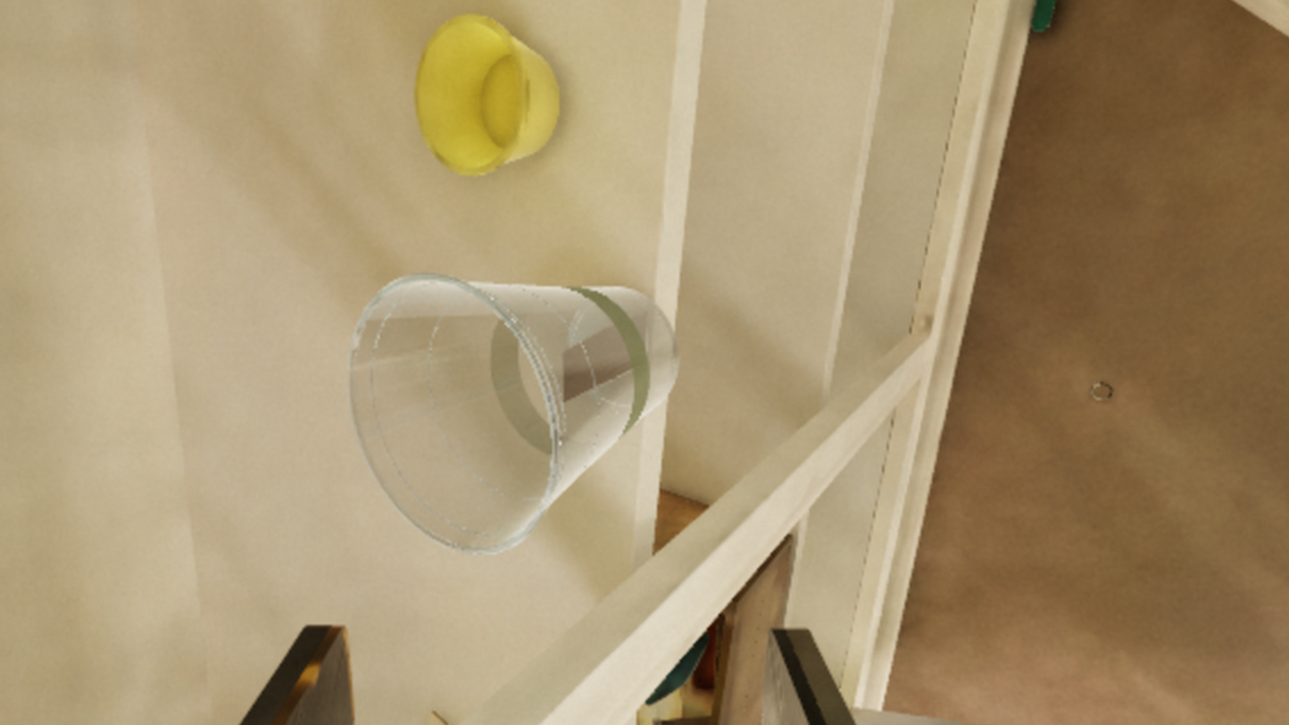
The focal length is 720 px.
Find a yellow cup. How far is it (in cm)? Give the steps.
Position in the image: (503, 89)
Opposite edges: (420, 54), (540, 148)
Apparent size = √((540 - 420)² + (148 - 54)²) = 152 px
Physical size ≈ 6.0 cm
Depth = focal length · physical size / apparent size = 720 · 6.0 / 152 = 28.4 cm
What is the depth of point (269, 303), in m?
0.45
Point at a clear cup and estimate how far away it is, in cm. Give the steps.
Position in the image: (469, 455)
Opposite edges: (379, 489), (579, 286)
Apparent size = √((579 - 379)² + (489 - 286)²) = 285 px
Physical size ≈ 9.9 cm
Depth = focal length · physical size / apparent size = 720 · 9.9 / 285 = 25.0 cm
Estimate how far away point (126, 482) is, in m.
0.53
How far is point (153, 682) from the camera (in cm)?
57.9
